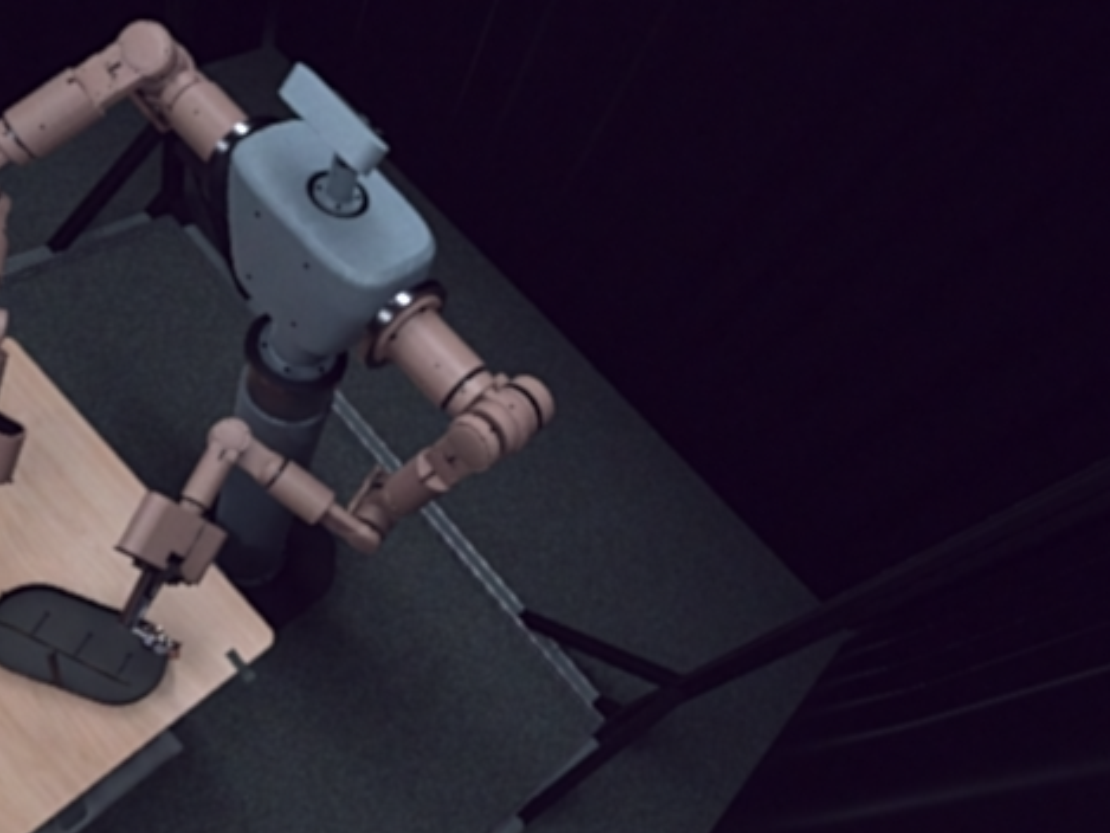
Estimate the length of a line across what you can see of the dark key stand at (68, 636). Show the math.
Real size ~ 16.4 cm
Edge pixels: (50, 686), (84, 596)
Apparent size = sqrt((84 - 50)**2 + (686 - 596)**2) = 96 px
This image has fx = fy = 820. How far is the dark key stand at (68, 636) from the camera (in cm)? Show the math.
Depth = focal length * real size / apparent size = 820 * 16.4 / 96 = 140.1 cm
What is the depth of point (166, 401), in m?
2.372
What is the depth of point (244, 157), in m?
1.141
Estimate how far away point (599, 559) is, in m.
2.659
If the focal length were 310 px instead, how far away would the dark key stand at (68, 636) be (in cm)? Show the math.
Depth = focal length * real size / apparent size = 310 * 16.4 / 96 = 53.0 cm
